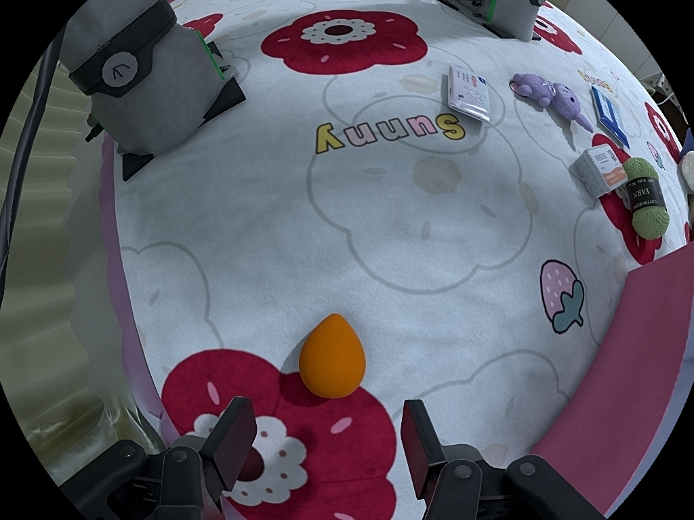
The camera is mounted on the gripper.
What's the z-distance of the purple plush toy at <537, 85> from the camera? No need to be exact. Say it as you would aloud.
twenty-one centimetres
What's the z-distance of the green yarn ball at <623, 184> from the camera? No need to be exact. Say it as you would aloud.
nineteen centimetres
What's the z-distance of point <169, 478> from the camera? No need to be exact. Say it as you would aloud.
four centimetres
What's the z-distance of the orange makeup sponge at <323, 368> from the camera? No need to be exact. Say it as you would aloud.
thirteen centimetres
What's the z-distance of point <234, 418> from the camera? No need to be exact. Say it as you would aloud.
seven centimetres
